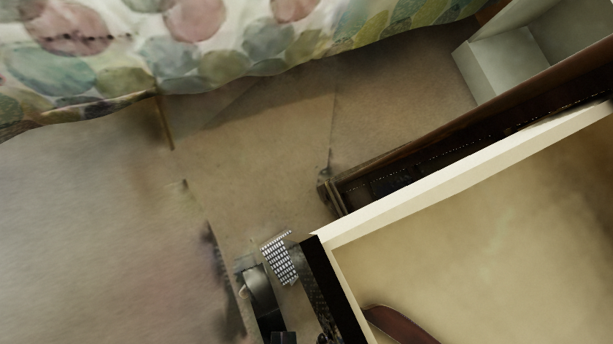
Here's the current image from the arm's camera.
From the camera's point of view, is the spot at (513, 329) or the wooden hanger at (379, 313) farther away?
the spot at (513, 329)
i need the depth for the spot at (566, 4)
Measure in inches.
about 44.6 inches
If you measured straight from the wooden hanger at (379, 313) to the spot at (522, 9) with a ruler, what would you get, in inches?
about 52.9 inches
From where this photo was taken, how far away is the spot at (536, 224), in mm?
about 276 millimeters
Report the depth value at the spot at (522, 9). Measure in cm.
about 105.7 centimeters
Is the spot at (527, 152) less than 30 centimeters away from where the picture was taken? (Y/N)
Y
